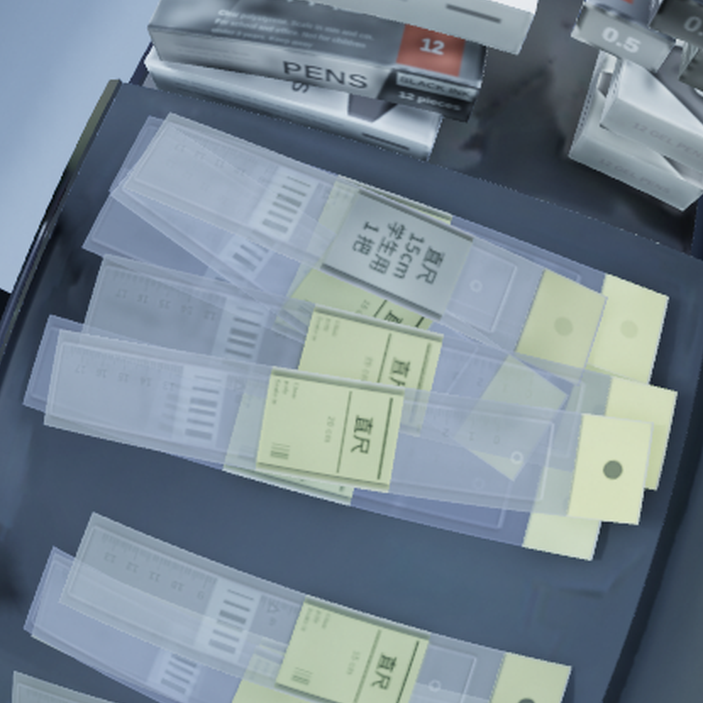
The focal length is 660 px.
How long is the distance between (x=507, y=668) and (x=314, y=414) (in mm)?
131

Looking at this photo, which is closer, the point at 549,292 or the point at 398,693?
the point at 398,693

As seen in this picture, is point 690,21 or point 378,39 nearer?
point 690,21

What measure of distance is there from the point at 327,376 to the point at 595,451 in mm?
110

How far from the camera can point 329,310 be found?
25.9 centimetres

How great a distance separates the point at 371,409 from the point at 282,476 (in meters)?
0.044

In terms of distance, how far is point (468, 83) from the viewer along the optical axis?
9.80 inches

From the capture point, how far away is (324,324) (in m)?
0.258

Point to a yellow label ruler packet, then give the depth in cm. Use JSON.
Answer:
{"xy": [258, 193], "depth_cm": 26.7}

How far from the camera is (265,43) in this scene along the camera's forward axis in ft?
0.821

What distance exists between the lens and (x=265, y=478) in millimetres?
254

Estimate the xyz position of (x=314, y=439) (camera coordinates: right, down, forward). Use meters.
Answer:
(-0.014, 0.034, 0.251)

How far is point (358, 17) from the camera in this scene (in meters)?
0.253

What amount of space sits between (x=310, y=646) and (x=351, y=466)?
0.074 m

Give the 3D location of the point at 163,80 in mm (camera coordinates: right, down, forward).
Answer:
(-90, -130, 290)

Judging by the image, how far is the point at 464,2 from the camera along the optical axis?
0.737ft

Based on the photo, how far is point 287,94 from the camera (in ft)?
0.902
